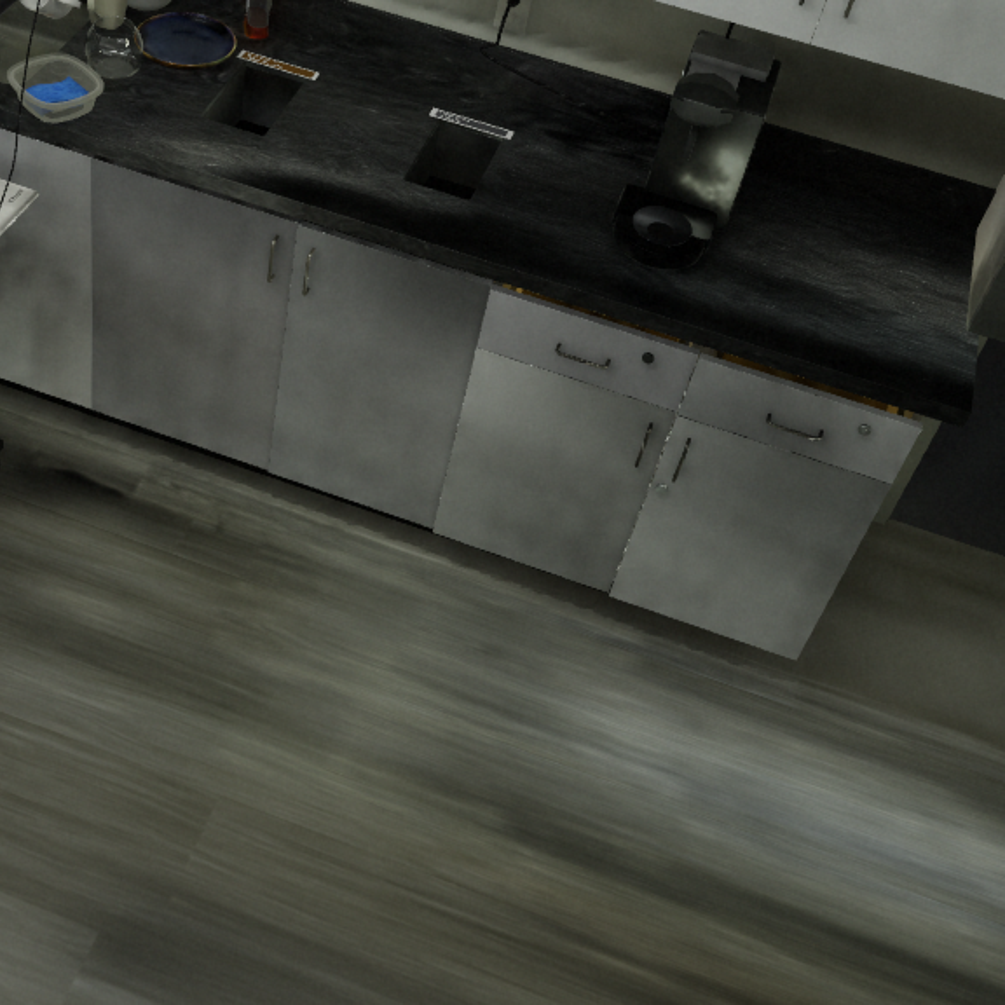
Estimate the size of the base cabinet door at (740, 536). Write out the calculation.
Physical size ≈ 42.8 cm
Endpoints: (644, 503), (844, 572)
Apparent size = √((844 − 644)² + (572 − 503)²) = 212 px
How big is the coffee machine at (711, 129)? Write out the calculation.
Physical size ≈ 50.7 cm
Endpoints: (647, 264), (753, 43)
Apparent size = √((753 − 647)² + (264 − 43)²) = 245 px
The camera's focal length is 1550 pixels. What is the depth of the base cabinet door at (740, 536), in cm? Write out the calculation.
Distance = focal length × physical size / apparent size = 1550 × 42.8 / 212 = 312.9 cm
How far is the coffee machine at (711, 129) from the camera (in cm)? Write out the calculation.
Distance = focal length × physical size / apparent size = 1550 × 50.7 / 245 = 320.8 cm
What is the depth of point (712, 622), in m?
3.402
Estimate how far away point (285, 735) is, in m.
3.231
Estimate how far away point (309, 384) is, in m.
3.370
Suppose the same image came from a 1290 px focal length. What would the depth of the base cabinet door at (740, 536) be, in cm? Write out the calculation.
Distance = focal length × physical size / apparent size = 1290 × 42.8 / 212 = 260.4 cm
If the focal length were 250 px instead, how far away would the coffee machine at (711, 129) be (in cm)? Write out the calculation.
Distance = focal length × physical size / apparent size = 250 × 50.7 / 245 = 51.7 cm
